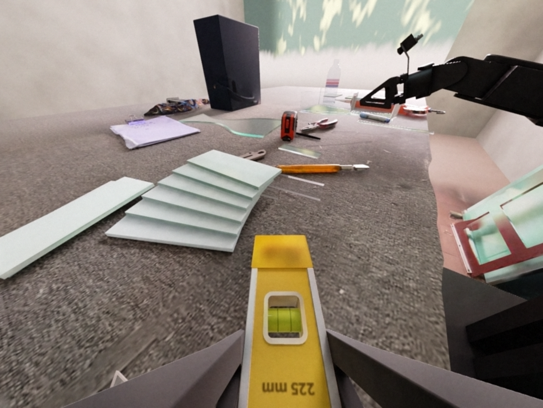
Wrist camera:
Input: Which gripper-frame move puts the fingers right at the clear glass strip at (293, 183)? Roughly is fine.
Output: Right: 3 cm; up: 12 cm; forward: 15 cm
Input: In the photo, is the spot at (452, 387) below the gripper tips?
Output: Yes
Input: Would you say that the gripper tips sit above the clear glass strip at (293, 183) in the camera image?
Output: No
